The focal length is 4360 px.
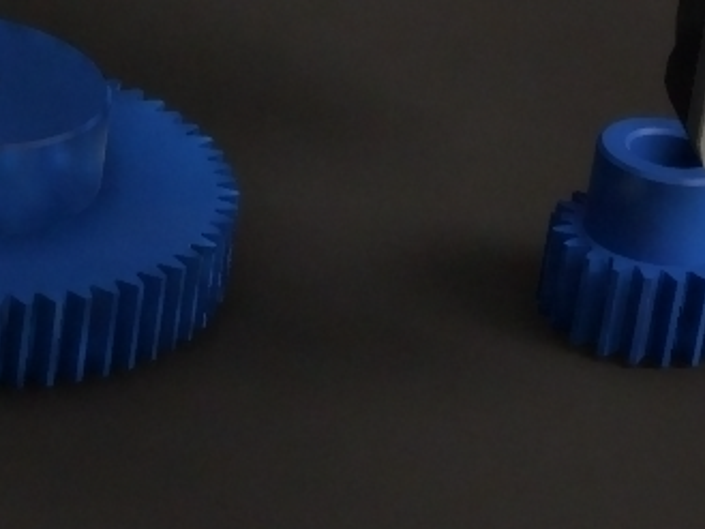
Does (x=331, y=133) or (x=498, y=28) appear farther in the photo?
(x=498, y=28)

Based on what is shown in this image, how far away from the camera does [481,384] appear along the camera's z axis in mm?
454

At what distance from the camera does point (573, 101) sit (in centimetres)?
52.0

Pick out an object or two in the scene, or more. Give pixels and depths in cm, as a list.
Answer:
- small blue gear [656,296]: 46.0 cm

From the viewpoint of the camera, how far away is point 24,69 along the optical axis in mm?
459

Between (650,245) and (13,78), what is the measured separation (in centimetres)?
6.9

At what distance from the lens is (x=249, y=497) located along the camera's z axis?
42.7cm

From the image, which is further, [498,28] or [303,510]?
[498,28]

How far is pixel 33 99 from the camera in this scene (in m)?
0.45

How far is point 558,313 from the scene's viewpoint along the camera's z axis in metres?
0.47

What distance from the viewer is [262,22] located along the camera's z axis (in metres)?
0.53

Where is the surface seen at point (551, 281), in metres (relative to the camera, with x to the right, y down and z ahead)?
(0.021, 0.002, 0.467)

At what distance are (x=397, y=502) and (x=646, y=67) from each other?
0.12m

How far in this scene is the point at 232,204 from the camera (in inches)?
18.12

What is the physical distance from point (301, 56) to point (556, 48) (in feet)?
0.11

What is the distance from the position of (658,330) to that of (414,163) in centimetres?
4.9

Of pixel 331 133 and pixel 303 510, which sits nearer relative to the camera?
pixel 303 510

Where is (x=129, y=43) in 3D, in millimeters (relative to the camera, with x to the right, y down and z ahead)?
(-27, -26, 518)
